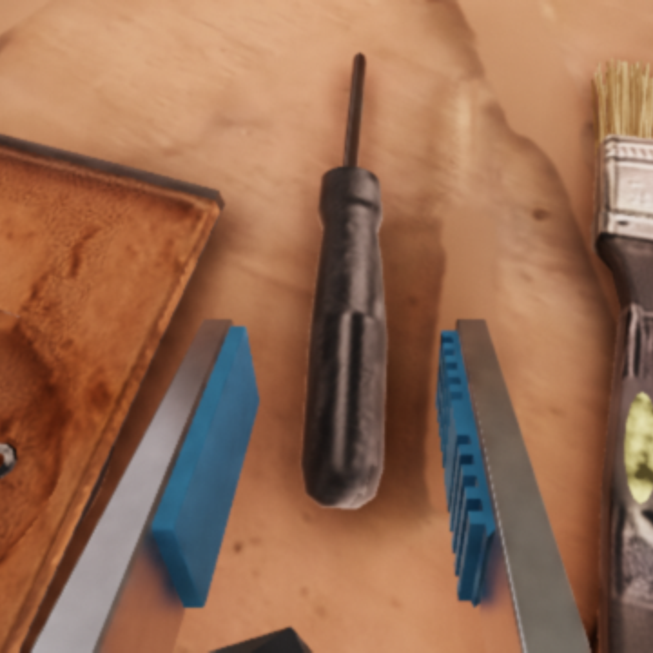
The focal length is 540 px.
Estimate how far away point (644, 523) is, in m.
0.12
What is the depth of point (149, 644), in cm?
7.0
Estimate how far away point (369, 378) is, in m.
0.12
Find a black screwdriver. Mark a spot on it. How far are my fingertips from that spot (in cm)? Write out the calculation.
Where the fingertips would meet: at (345, 365), depth: about 11.5 cm
Black screwdriver: at (360, 450), depth: about 11.6 cm
Ahead = object depth - fingertip depth = 11.6 - 11.5 = 0.1 cm
Right of the fingertips: about 0.3 cm
Down from the fingertips: about 1.9 cm
Distance = sqrt(ahead^2 + right^2 + down^2) = sqrt(0.1^2 + 0.3^2 + 1.9^2) = 1.9 cm
